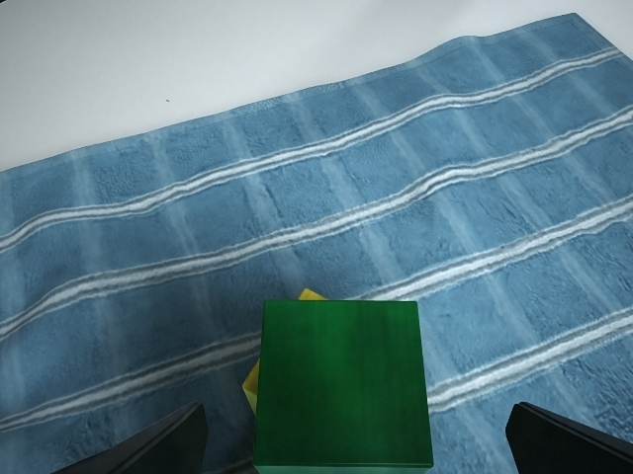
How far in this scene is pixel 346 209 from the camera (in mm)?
307

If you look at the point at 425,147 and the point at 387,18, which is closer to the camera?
the point at 425,147

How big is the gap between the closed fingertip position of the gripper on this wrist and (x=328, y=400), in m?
0.026

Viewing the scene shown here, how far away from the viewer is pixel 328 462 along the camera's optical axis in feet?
0.458

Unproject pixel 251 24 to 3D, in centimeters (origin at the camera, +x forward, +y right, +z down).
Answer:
(40.8, -5.2, -17.0)

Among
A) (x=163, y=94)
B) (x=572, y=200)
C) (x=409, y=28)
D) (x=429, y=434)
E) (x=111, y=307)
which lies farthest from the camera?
(x=409, y=28)

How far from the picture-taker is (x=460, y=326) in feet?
0.876

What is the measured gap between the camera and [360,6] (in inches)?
16.55

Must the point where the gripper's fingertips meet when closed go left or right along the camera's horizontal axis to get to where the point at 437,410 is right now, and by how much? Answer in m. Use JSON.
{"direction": "right", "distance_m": 0.048}

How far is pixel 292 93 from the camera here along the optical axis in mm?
357

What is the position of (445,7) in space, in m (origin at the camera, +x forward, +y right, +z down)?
(0.420, 0.106, -0.189)

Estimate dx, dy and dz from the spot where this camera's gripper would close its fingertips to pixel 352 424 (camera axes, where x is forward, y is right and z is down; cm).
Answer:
(2.2, 0.0, 1.0)

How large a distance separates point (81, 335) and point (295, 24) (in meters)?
0.285

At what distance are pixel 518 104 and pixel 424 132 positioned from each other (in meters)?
0.079

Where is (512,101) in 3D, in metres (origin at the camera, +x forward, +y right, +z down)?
(0.357, 0.137, -0.095)

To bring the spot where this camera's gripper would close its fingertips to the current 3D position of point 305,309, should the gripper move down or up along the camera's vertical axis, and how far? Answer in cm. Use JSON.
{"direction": "up", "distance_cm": 2.0}

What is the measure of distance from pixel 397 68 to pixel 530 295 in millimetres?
193

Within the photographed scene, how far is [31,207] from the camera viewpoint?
0.305m

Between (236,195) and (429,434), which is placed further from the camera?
(236,195)

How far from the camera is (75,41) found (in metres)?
0.396

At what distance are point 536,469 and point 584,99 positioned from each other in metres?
0.318

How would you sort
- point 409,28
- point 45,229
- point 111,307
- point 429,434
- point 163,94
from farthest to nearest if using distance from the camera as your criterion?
1. point 409,28
2. point 163,94
3. point 45,229
4. point 111,307
5. point 429,434

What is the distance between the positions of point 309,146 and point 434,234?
10.1 centimetres

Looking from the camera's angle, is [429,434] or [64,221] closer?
[429,434]

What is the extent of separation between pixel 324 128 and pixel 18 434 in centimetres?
24.2

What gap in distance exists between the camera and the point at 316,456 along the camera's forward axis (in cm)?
14.0

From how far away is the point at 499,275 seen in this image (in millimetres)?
283
